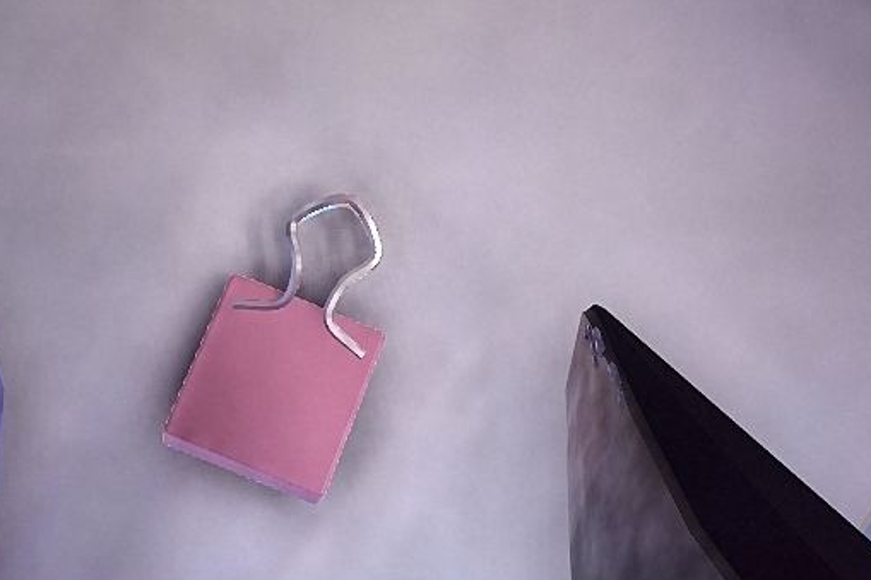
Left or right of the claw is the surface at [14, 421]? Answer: left
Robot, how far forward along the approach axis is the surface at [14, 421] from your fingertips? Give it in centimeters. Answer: about 2.2 cm
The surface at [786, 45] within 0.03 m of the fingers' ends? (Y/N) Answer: N
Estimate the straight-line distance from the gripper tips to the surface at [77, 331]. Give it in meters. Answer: about 0.040 m
